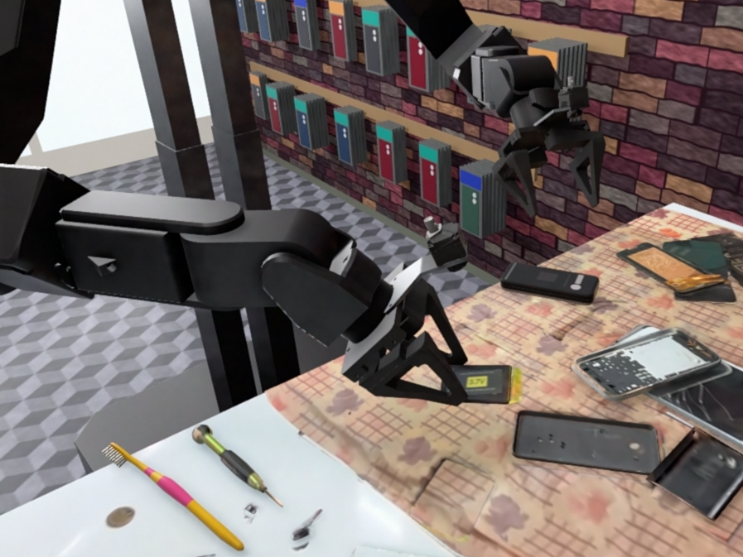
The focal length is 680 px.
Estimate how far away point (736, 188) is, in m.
1.527
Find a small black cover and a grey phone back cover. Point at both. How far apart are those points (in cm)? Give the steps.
Small black cover: pixel (704, 477), depth ≈ 59.9 cm
Grey phone back cover: pixel (564, 437), depth ≈ 64.7 cm
Gap across the image ≈ 11.5 cm
Depth gap = 64.7 - 59.9 = 4.8 cm
Total distance = √(gap across the image² + depth gap²) = √(11.5² + 4.8²) = 12.5 cm
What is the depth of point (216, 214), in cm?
51.8
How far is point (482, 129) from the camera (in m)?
2.145
